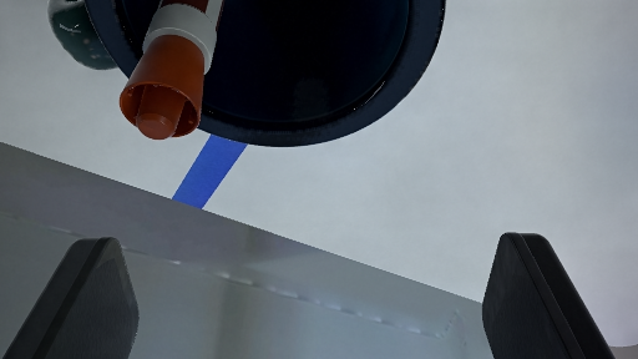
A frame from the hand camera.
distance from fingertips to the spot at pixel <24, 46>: 25 cm
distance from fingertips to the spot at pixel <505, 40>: 21 cm
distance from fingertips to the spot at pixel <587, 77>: 24 cm
